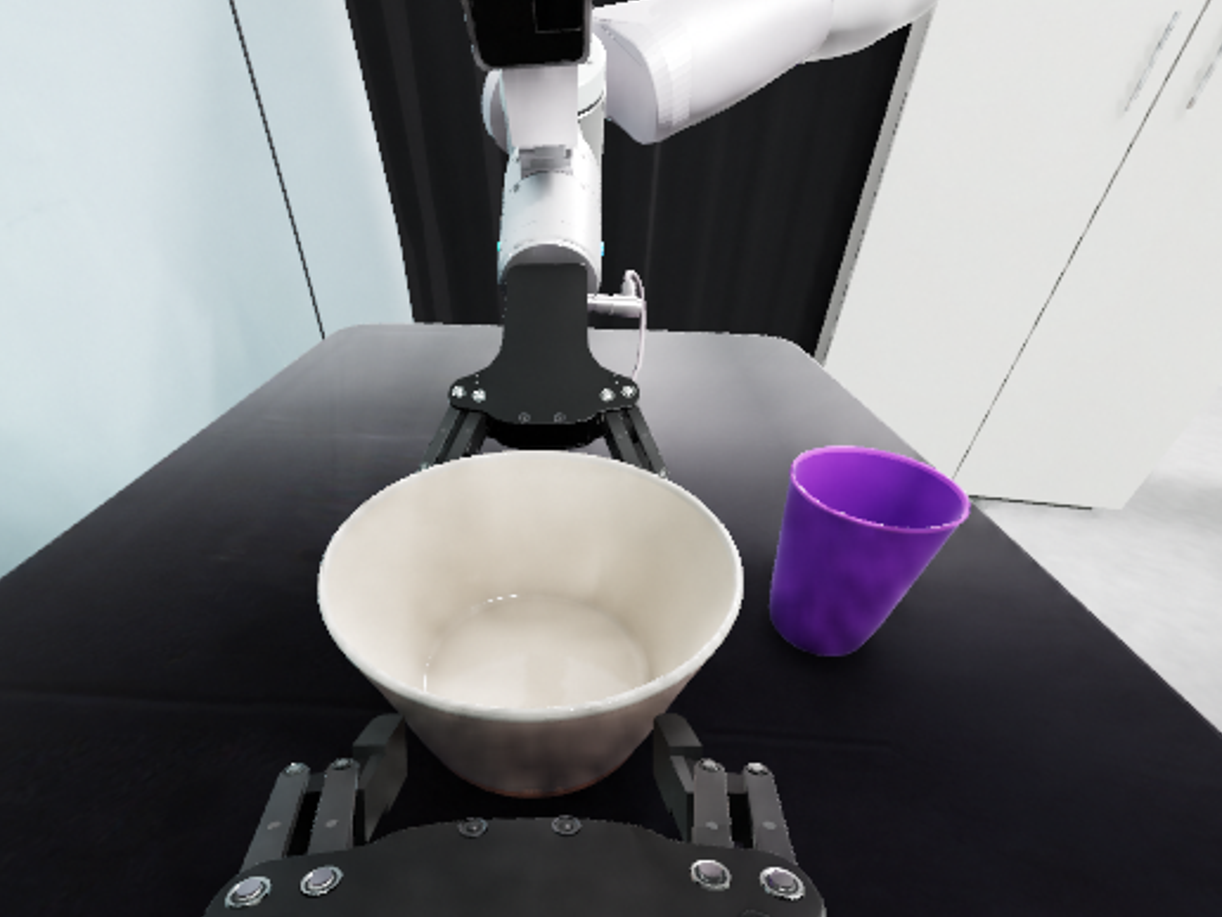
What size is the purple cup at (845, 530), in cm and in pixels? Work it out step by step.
Actual size ≈ 9.4 cm
Edge pixels: (772, 625), (904, 457)
Apparent size = √((904 - 772)² + (625 - 457)²) = 214 px
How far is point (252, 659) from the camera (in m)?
0.246
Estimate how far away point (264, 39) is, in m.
0.903
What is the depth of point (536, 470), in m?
0.221
